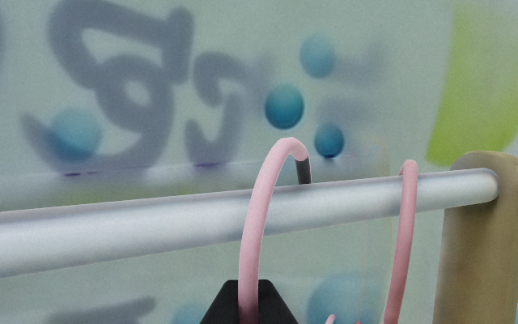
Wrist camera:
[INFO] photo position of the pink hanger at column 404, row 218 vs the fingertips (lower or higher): higher
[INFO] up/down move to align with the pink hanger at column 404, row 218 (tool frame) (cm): 1.2 up
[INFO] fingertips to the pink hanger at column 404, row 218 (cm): 4.8
